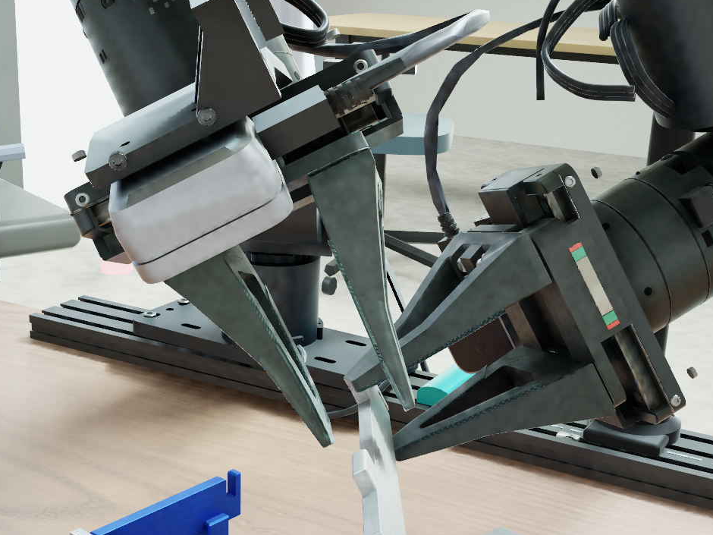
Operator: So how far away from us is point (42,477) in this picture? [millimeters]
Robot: Estimated at 660 millimeters.
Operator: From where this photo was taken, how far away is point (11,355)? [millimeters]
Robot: Maybe 845 millimeters.
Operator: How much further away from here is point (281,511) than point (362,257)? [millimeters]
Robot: Looks like 287 millimeters.
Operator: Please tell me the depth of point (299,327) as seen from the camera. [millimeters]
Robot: 776 millimeters from the camera.
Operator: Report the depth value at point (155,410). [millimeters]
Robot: The depth is 757 millimeters.
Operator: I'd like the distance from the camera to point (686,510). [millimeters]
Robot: About 646 millimeters.
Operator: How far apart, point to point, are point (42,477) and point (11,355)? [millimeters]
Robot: 205 millimeters
